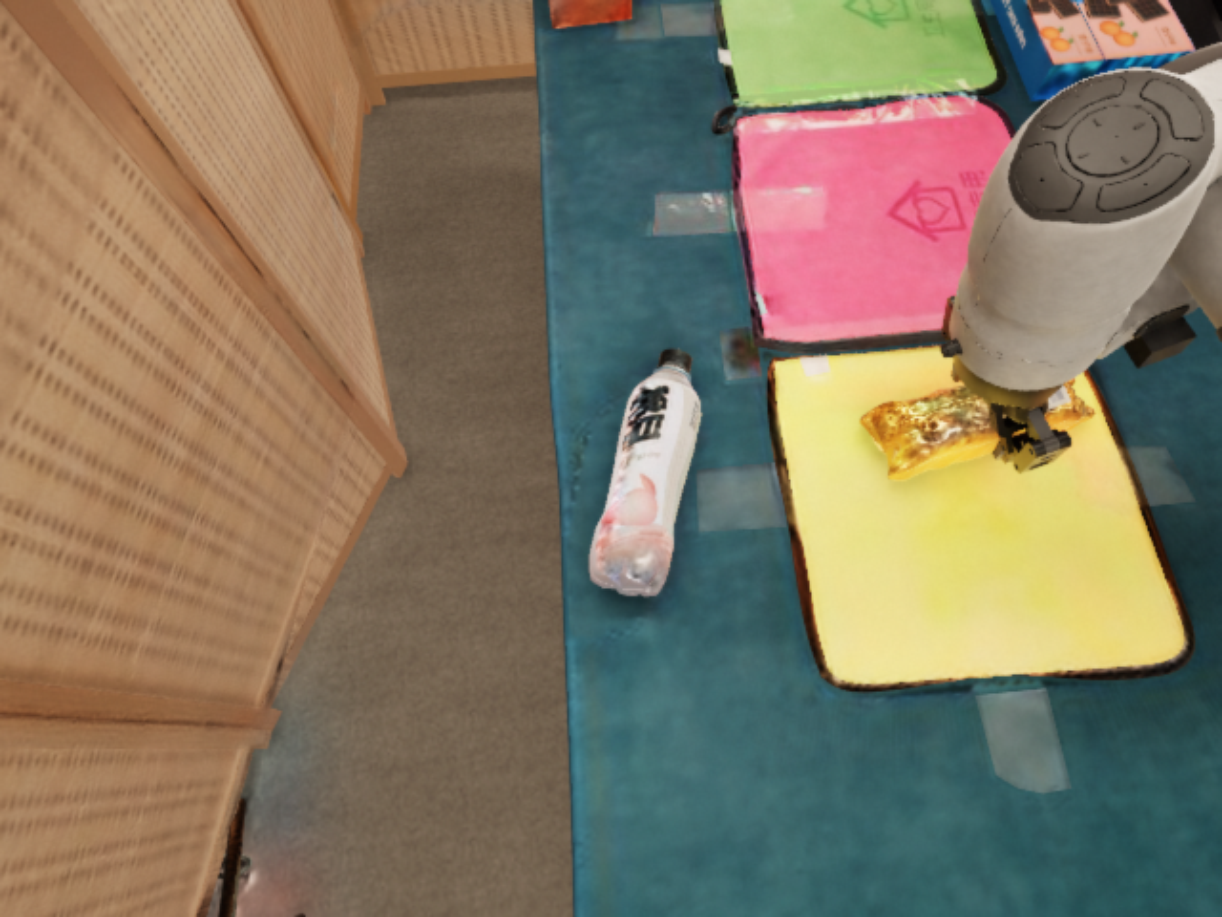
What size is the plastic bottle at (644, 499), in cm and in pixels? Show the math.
Real size ~ 19.5 cm
Endpoints: (621, 594), (677, 367)
Size in pixels = sqrt((677 - 621)**2 + (594 - 367)**2) = 234 px
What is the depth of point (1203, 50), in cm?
34.1
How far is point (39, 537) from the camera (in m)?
0.68
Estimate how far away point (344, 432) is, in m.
1.16
